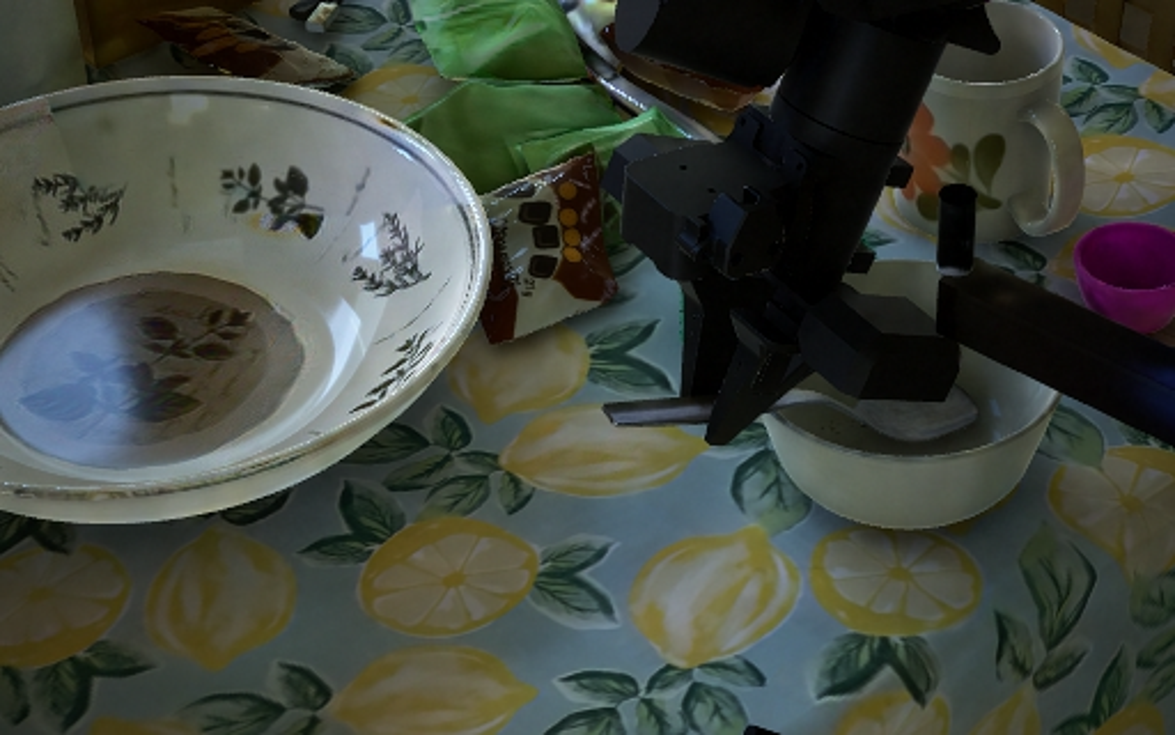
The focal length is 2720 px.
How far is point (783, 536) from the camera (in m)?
1.230
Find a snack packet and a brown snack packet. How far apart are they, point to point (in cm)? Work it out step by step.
Snack packet: pixel (221, 40), depth ≈ 150.0 cm
Brown snack packet: pixel (565, 265), depth ≈ 136.5 cm
Difference across the image ≈ 23.0 cm
Depth difference = 150.0 - 136.5 = 13.5 cm
Straight-line distance = √(difference across the image² + depth difference²) = √(23.0² + 13.5²) = 26.7 cm
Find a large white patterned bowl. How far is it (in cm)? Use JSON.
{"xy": [138, 304], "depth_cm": 136.5}
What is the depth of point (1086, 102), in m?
1.491
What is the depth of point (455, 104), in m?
1.459
